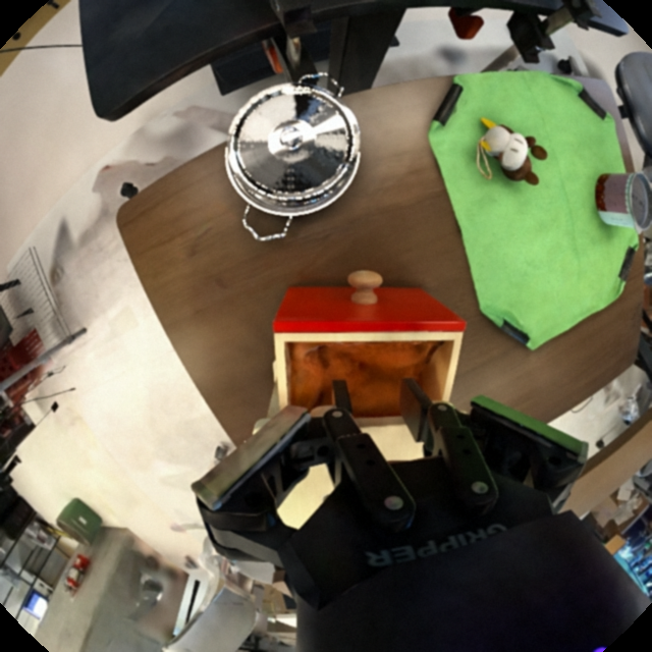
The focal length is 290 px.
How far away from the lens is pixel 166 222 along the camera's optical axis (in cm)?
22.8

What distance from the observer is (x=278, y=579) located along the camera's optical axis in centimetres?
23.3

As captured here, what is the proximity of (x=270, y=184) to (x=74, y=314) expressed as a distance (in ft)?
4.416

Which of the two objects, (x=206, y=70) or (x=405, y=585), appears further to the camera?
(x=206, y=70)

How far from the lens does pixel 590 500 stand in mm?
225

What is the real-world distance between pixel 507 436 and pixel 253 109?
0.253 m

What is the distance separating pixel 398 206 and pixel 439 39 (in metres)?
1.089

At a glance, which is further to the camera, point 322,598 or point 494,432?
point 494,432

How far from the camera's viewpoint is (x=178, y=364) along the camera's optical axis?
106.9 cm

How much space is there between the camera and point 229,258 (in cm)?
24.2

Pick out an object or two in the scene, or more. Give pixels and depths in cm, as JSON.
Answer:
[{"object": "can", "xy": [614, 192], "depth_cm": 18.3}, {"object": "silver pot lid", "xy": [279, 133], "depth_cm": 17.2}, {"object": "wooden box", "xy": [350, 306], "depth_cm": 19.1}]

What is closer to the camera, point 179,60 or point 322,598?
point 322,598

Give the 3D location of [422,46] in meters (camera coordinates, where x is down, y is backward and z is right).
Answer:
(-0.990, -0.667, 0.341)

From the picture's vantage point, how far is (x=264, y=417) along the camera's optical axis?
30.0cm

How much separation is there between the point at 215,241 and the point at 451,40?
1.201 metres

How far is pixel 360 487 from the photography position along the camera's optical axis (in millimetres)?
73

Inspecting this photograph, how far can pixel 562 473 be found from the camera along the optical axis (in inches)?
2.68

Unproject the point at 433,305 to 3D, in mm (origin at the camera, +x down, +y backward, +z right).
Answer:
(-15, -196, 75)
